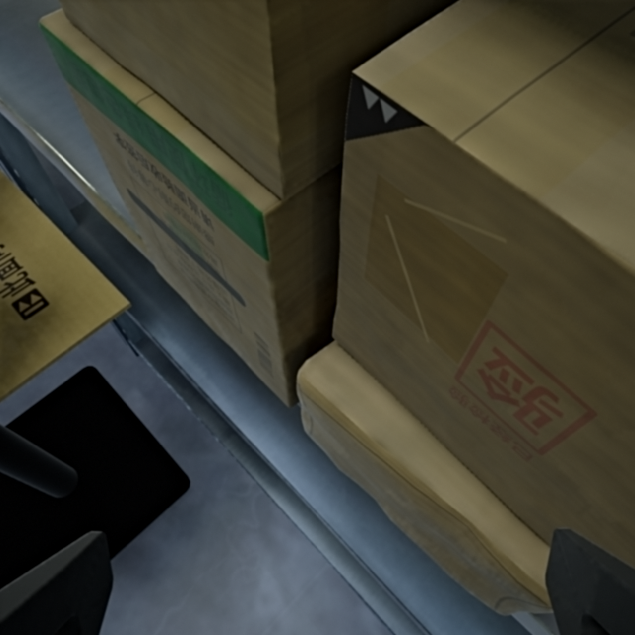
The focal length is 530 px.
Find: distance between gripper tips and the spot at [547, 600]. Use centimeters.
13 cm
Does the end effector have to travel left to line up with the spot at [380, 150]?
nope
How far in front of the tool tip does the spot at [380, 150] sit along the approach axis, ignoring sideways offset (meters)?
0.05 m
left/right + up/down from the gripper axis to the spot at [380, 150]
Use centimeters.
right: 1 cm, then up: 8 cm
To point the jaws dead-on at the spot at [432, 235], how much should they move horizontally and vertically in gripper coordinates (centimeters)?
right: 3 cm, then up: 5 cm
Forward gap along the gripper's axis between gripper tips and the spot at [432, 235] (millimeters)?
51 mm
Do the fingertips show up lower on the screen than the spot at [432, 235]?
yep
